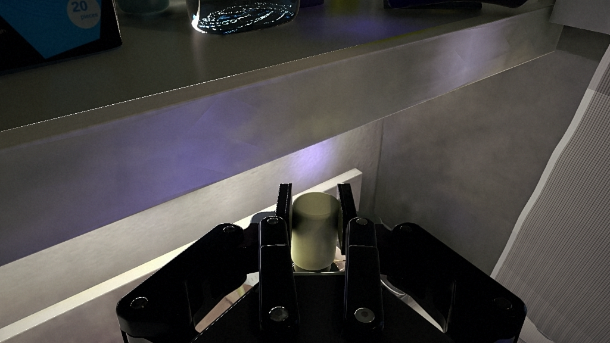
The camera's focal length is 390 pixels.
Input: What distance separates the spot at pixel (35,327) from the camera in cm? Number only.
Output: 53
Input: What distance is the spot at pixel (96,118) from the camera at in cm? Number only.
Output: 19
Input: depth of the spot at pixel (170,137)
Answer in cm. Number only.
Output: 21
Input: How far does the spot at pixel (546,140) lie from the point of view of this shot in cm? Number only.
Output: 53
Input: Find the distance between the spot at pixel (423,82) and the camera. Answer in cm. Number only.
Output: 33
